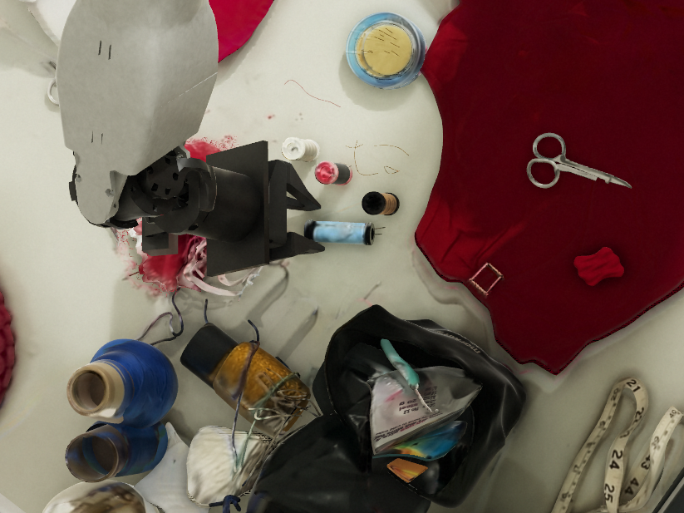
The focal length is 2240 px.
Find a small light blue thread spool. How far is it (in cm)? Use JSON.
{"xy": [366, 232], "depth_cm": 187.4}
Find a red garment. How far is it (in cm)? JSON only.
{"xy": [609, 7], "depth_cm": 182.1}
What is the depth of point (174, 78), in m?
1.634
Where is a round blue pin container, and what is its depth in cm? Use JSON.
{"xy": [386, 62], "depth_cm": 186.1}
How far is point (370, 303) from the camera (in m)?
1.893
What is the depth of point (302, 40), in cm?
190.6
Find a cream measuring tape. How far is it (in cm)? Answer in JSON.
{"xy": [664, 431], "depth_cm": 179.4}
